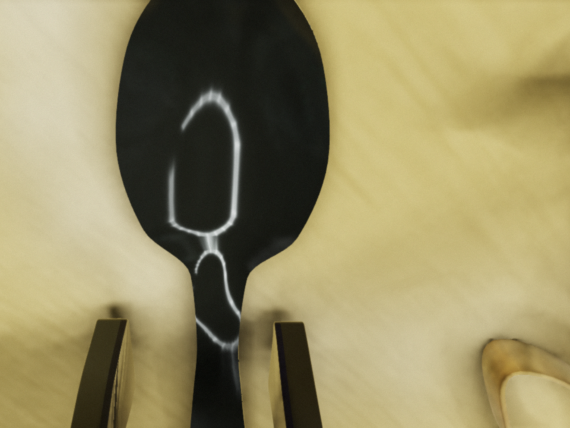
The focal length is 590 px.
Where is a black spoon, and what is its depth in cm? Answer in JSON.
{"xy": [205, 96], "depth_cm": 10.6}
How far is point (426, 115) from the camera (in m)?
0.110
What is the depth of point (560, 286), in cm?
13.1
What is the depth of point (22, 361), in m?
0.148
